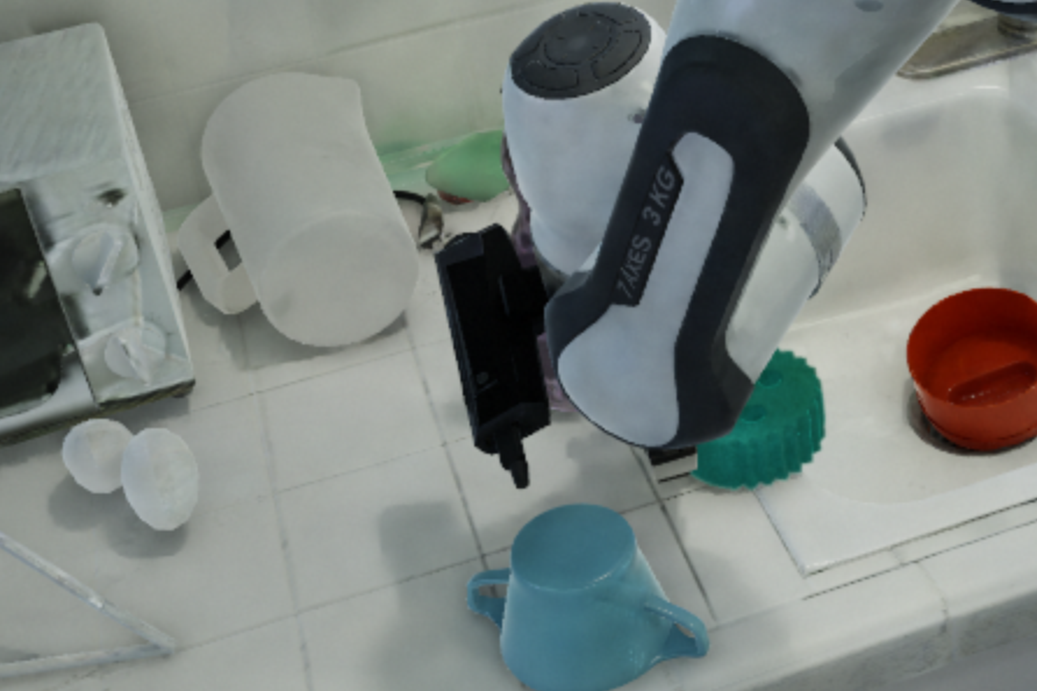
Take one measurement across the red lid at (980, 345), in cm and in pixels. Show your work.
True size ≈ 13.4 cm
Endpoints: (962, 291), (1013, 443)
Size in the image = √((1013 − 962)² + (443 − 291)²) = 160 px
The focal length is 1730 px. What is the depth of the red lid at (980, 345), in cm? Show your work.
Distance from the camera = focal length × true size ÷ size in the image = 1730 × 13.4 ÷ 160 = 144.9 cm
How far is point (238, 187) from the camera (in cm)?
123.3
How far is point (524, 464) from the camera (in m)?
0.880
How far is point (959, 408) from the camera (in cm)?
134.3
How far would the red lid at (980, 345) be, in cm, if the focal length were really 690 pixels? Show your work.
Distance from the camera = focal length × true size ÷ size in the image = 690 × 13.4 ÷ 160 = 57.8 cm
